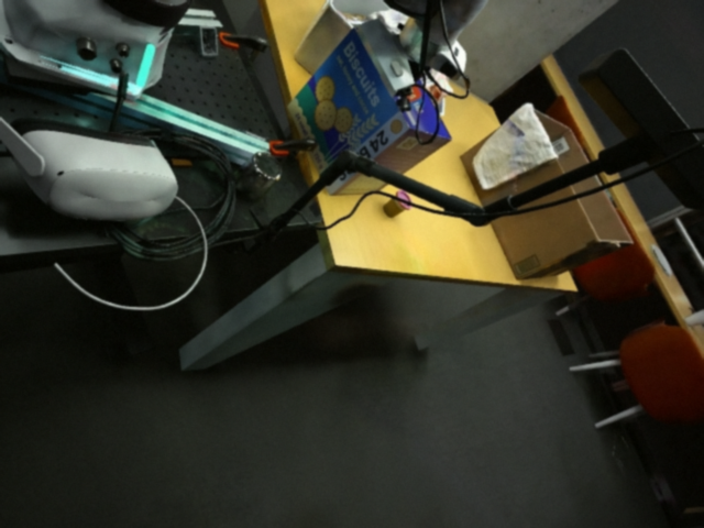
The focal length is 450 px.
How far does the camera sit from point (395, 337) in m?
2.085

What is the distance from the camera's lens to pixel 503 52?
1753mm

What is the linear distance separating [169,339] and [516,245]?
1.102 meters

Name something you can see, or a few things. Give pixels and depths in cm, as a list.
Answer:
- dark shiny cylinder [253,182]: 76.2 cm
- white hand towel [518,140]: 136.4 cm
- white headset [135,187]: 55.0 cm

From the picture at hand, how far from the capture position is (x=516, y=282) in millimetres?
1401

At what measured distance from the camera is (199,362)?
1319 millimetres

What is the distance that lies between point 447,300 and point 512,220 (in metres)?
1.159

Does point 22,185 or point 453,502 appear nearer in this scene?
point 22,185

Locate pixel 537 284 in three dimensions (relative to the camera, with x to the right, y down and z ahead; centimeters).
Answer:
(61.7, 6.8, 150.4)

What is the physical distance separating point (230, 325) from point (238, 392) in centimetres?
37.7

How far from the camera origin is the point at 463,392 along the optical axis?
2.246 metres

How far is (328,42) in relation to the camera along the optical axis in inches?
41.70

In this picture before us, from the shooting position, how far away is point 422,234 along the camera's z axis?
114.9cm

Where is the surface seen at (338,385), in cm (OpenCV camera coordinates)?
(-5.3, 46.6, 173.3)

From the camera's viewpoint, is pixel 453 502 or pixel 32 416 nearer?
pixel 32 416

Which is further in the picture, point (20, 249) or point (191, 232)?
point (191, 232)

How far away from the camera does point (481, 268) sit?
1.281 metres

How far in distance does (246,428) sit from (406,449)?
722mm
